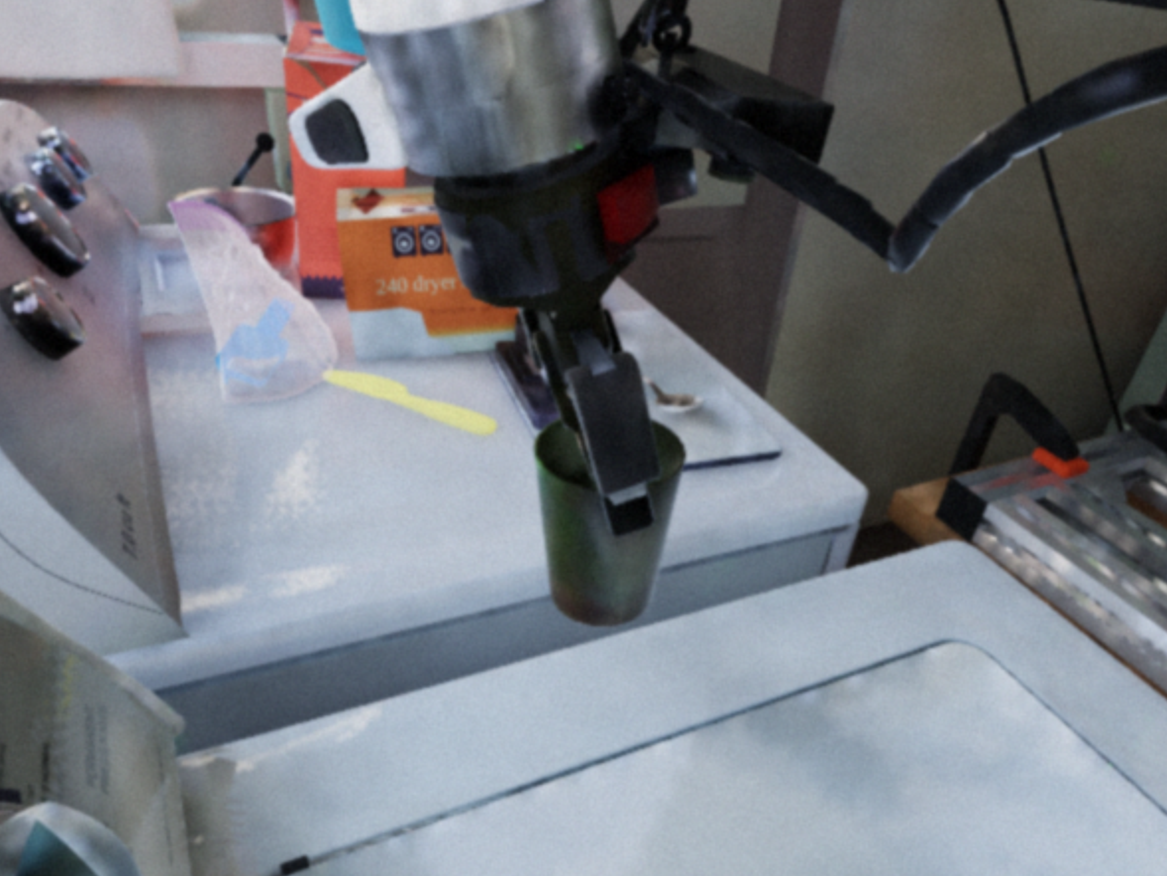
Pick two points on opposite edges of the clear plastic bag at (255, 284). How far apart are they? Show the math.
Real size: about 14.7 cm
Endpoints: (237, 220), (287, 398)
Size in the image = sqrt((287 - 237)^2 + (398 - 220)^2) = 185 px
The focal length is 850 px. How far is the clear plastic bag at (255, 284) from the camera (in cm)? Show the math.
Distance = focal length * real size / size in the image = 850 * 14.7 / 185 = 67.5 cm
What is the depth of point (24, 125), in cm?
78.5
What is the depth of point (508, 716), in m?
0.466
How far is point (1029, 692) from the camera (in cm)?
52.0
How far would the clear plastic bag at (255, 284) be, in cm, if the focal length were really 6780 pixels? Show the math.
Distance = focal length * real size / size in the image = 6780 * 14.7 / 185 = 538.7 cm
